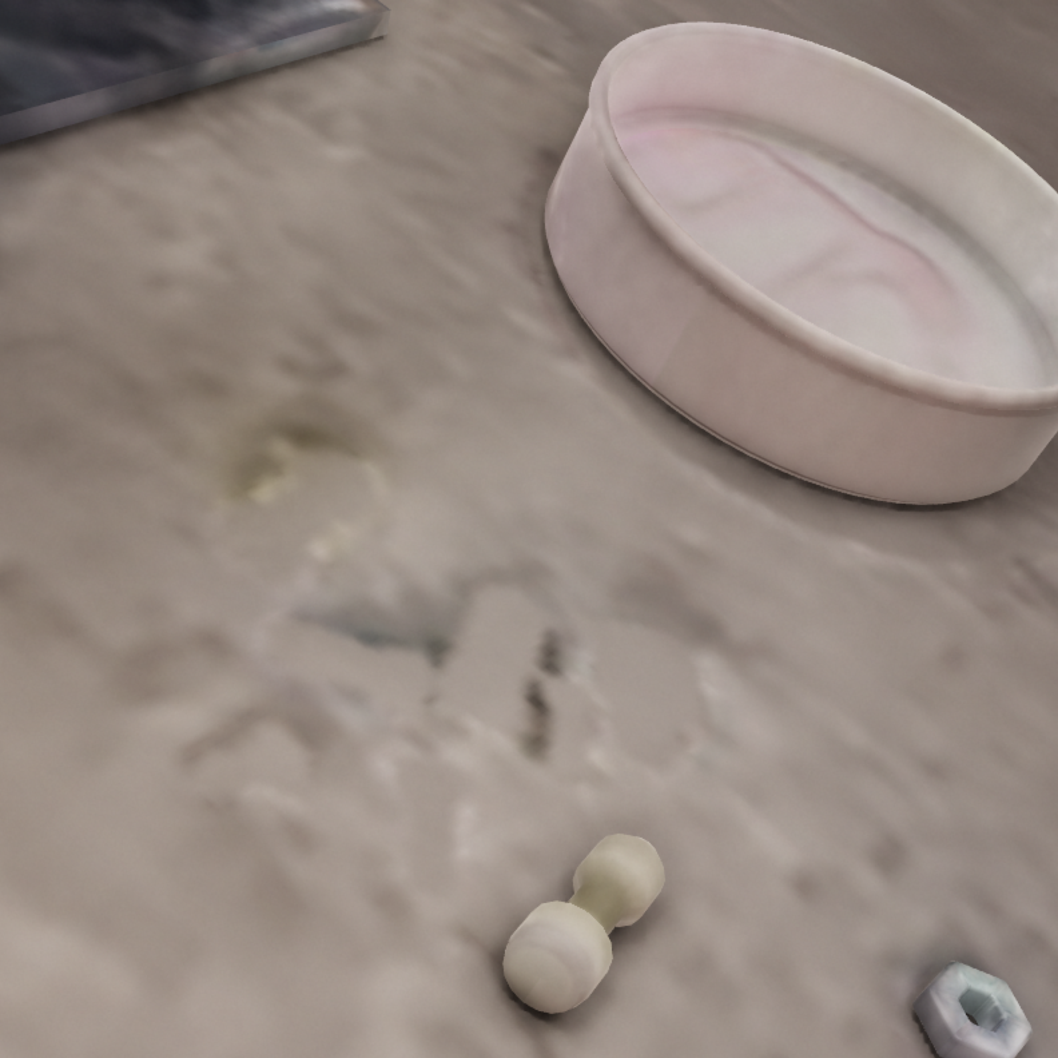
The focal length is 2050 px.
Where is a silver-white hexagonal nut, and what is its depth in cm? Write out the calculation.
Pixel: (953, 998)
Edges: (931, 980), (1014, 1057)
Span in the image = √((1014 − 931)² + (1057 − 980)²) = 113 px
Actual span ≈ 1.4 cm
Depth = focal length × actual span ÷ span in the image = 2050 × 1.4 ÷ 113 = 25.4 cm
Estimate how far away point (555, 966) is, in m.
0.241
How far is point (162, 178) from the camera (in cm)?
34.0
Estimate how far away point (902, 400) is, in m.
0.332
